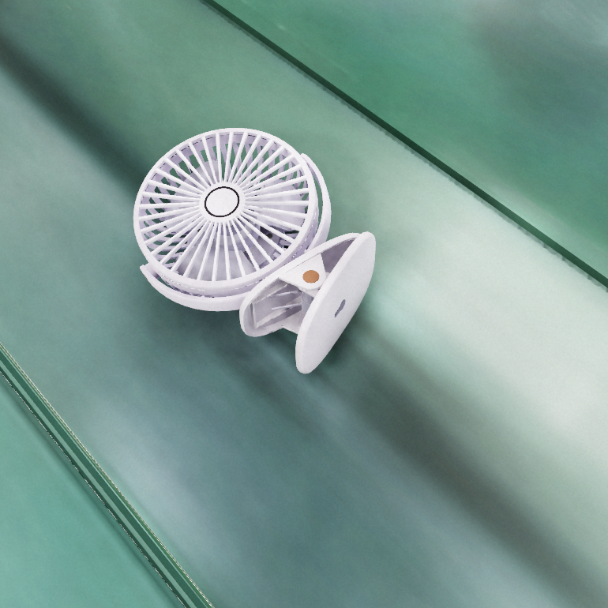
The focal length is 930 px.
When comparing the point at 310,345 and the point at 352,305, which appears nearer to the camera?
the point at 310,345

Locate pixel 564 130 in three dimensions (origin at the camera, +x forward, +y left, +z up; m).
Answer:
(0.725, -0.199, 0.132)

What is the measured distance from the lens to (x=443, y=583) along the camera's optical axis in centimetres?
58.6

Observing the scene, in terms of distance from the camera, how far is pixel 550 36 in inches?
30.45

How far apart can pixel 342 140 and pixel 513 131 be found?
0.138 m

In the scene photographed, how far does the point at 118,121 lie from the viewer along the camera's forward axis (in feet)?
2.768

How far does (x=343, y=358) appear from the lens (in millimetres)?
679

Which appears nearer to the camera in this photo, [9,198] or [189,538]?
[189,538]

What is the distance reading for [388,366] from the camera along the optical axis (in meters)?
0.668

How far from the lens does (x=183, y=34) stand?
2.892 feet

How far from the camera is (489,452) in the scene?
0.622 m

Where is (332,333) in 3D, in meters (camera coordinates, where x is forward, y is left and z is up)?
(0.658, -0.020, -0.021)

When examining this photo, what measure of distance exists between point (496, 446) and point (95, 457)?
290 mm

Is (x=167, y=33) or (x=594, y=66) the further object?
(x=167, y=33)

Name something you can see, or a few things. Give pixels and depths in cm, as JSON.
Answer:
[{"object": "white fan", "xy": [323, 302], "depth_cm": 61.5}]

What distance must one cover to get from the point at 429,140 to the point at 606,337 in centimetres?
21.2

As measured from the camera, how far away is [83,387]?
0.712 m

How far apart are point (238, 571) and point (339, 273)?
8.31 inches
